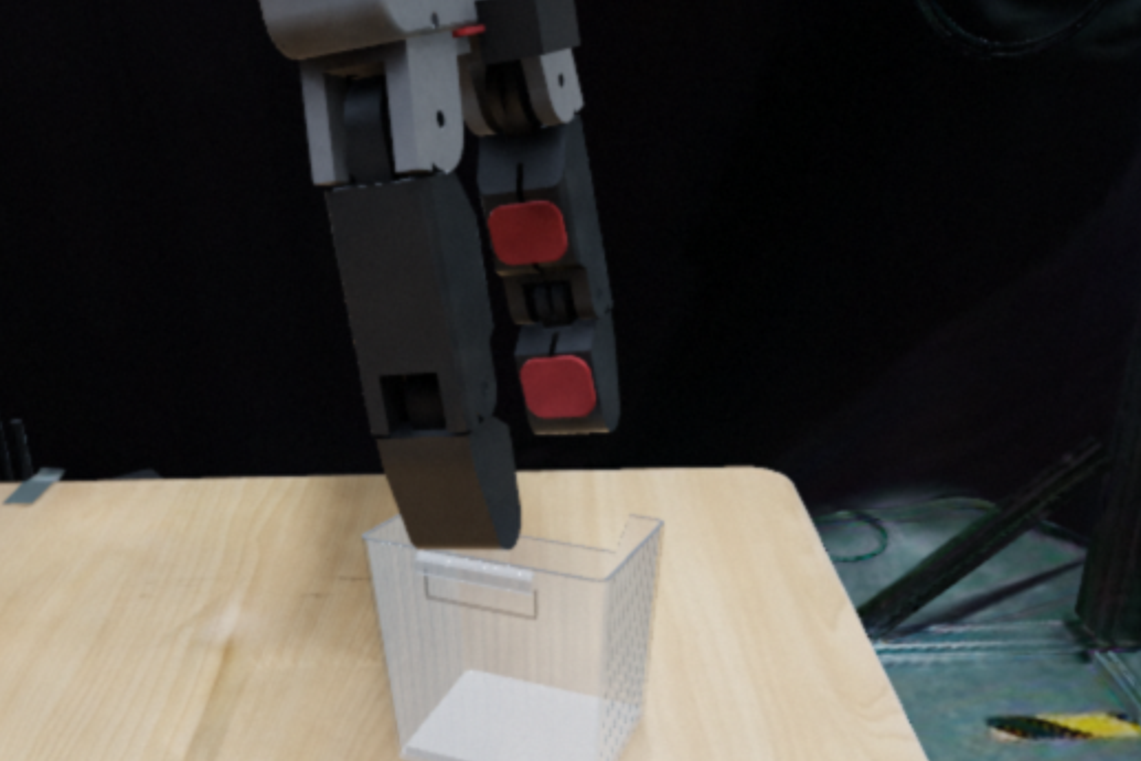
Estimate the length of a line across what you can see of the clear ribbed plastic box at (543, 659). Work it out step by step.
Physical size ≈ 12.3 cm
Opposite edges: (381, 659), (650, 659)
Size in pixels = 650 − 381 = 269 px
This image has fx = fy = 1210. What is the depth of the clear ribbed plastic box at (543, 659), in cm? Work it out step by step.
Distance from the camera = focal length × physical size / size in pixels = 1210 × 12.3 / 269 = 55.3 cm
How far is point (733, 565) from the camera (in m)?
0.711
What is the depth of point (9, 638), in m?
0.656
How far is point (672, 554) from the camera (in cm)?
72.5
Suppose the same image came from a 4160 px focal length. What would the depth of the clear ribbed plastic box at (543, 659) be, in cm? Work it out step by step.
Distance from the camera = focal length × physical size / size in pixels = 4160 × 12.3 / 269 = 190.2 cm
